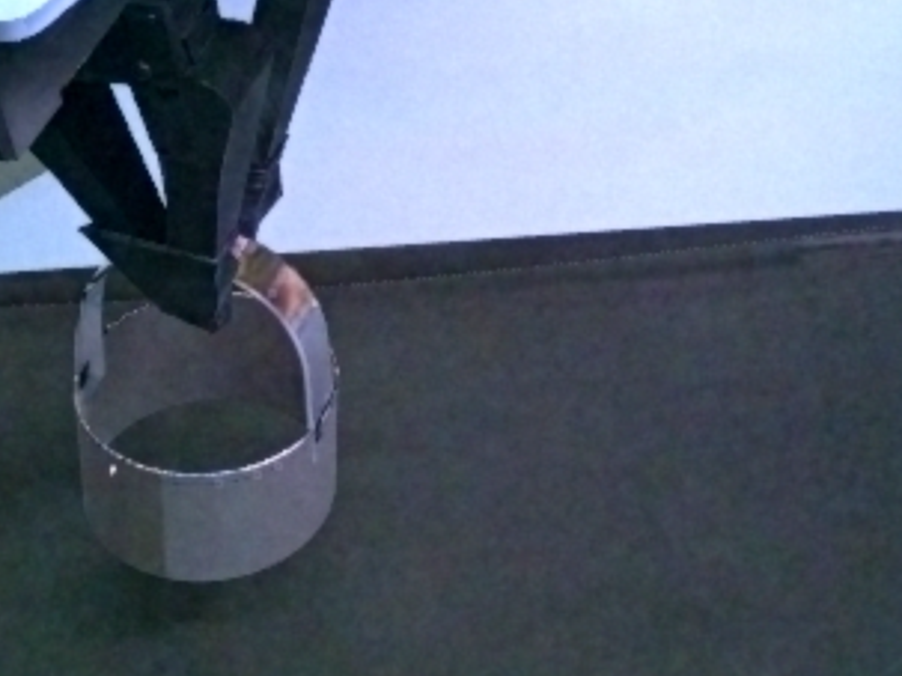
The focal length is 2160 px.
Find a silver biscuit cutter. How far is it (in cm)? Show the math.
Location: (126, 516)
Endpoints: (75, 407), (336, 407)
Size in the image = 336 - 75 = 261 px
Actual size ≈ 5.7 cm
Depth = focal length * actual size / size in the image = 2160 * 5.7 / 261 = 47.2 cm
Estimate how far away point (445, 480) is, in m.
0.533
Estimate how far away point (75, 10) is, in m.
0.332
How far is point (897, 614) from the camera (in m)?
0.510
